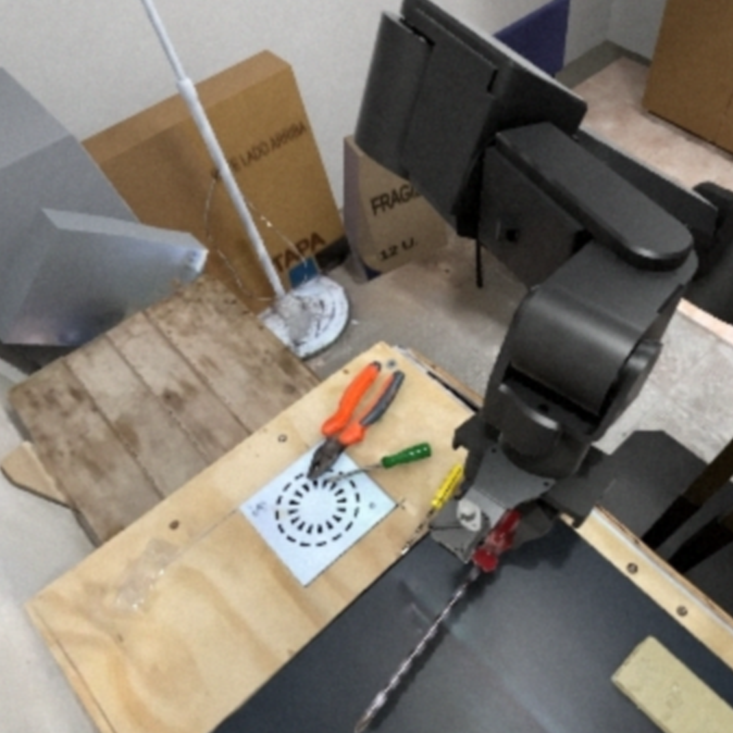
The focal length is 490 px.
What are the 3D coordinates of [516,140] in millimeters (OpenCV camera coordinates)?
(100, -134, 328)

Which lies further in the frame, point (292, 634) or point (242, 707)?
point (292, 634)

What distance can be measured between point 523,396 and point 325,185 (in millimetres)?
2025

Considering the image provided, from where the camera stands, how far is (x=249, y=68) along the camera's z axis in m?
1.909

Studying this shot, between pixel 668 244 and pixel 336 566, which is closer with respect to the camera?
pixel 668 244

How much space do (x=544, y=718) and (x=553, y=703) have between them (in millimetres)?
13

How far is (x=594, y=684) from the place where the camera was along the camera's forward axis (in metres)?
0.312

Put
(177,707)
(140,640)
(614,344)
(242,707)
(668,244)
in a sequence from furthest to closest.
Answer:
(140,640) > (177,707) > (242,707) > (668,244) > (614,344)

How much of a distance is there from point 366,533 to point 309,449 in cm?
15.9

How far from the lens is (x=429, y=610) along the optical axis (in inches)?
15.13

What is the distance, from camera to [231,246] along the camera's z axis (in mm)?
2078

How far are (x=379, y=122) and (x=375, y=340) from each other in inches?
67.23

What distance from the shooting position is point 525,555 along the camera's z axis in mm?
391

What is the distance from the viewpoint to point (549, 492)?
0.885 feet

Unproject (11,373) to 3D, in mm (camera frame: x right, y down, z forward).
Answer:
(-890, 66, 1586)

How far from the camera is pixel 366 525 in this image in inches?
24.81

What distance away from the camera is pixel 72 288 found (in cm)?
160.4
